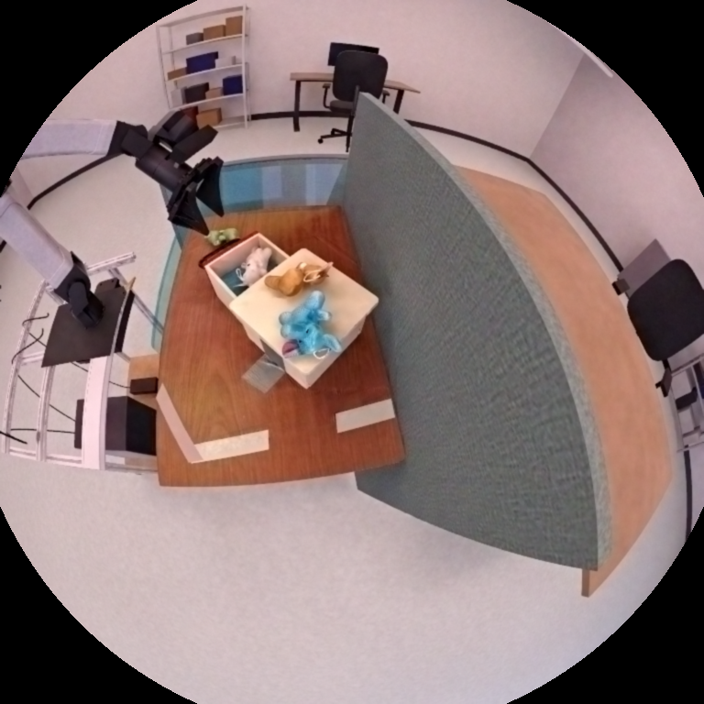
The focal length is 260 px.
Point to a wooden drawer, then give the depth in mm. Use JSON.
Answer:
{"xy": [234, 257], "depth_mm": 404}

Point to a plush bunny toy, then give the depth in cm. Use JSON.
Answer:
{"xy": [258, 269], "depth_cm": 38.7}

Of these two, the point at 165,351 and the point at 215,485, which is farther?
the point at 165,351

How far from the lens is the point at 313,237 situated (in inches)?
21.25

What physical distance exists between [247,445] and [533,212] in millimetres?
1231

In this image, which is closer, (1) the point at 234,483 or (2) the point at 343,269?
(1) the point at 234,483

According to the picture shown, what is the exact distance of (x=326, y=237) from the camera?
545 mm

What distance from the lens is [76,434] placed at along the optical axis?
1.530 feet

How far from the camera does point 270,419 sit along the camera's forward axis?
373 mm

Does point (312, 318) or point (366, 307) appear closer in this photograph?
point (312, 318)

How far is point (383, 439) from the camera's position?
1.257ft

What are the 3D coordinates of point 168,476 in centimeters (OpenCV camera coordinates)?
(-28.2, 19.1, 30.7)

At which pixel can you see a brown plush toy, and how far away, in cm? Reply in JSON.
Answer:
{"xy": [316, 276], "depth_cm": 33.8}

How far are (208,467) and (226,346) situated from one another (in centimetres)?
19.7

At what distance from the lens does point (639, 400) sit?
496mm

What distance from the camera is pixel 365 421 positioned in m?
0.392

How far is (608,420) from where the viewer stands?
0.444m

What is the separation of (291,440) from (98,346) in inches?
16.18

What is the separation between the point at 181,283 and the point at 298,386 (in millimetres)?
331

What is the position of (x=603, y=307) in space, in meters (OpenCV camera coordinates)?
(0.902, -0.159, 0.635)

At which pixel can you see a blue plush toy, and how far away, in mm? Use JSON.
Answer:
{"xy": [306, 335], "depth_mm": 291}
